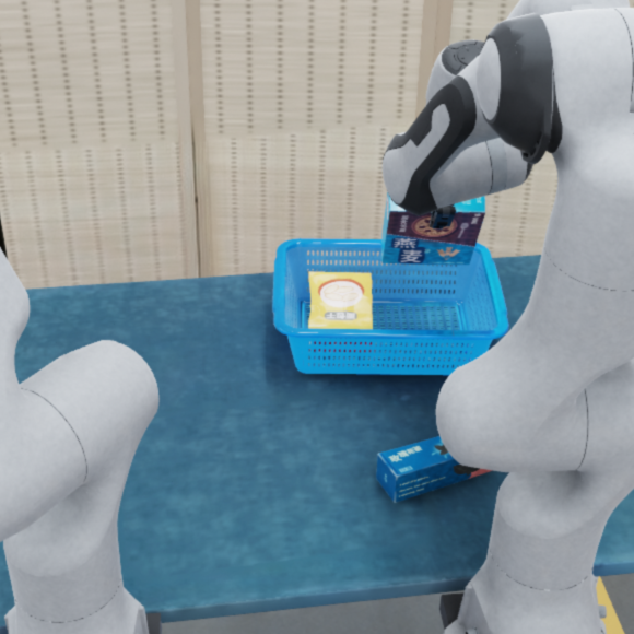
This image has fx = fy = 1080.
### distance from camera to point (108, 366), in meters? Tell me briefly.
Point (108, 366) sits 1.01 metres from the camera.

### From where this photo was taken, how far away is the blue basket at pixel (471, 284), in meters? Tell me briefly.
Along the camera's viewing axis, the blue basket at pixel (471, 284) is 1.77 metres out.

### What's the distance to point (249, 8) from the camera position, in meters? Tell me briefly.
Seen from the camera, point (249, 8) lies at a depth of 2.16 metres.

